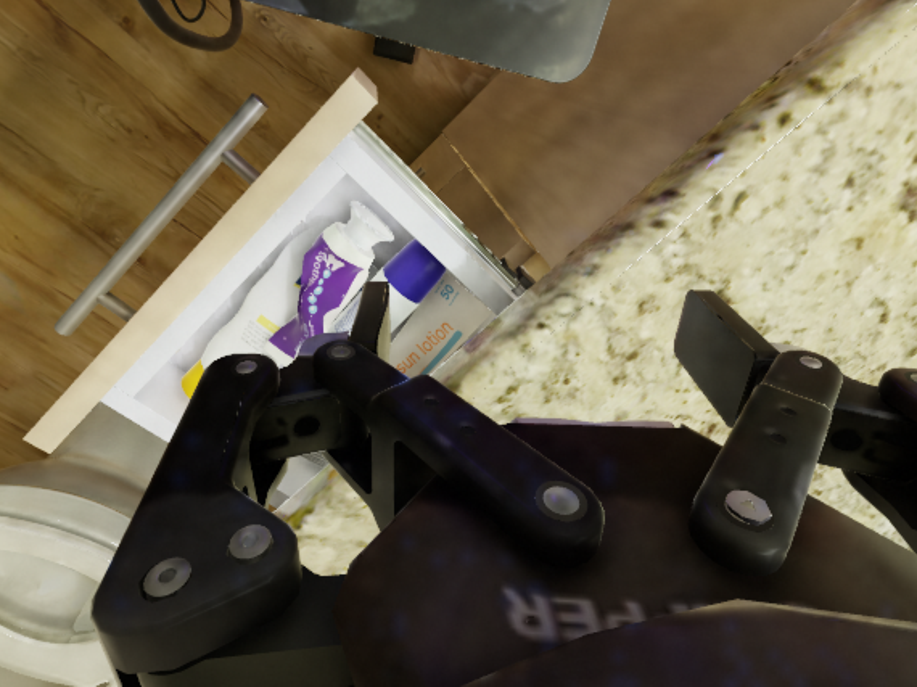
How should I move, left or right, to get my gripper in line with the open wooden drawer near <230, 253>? left
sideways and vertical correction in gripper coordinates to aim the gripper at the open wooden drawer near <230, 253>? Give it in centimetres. left 14.3 cm; down 3.4 cm
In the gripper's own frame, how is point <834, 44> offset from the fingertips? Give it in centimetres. right 15.6 cm; up 7.0 cm; forward 12.8 cm
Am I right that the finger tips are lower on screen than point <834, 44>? yes
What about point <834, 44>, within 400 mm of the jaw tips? yes
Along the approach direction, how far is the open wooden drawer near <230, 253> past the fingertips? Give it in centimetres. roughly 12.0 cm
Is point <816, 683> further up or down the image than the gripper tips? down
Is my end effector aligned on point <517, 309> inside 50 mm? no
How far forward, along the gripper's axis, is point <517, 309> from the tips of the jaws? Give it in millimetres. roughly 117 mm
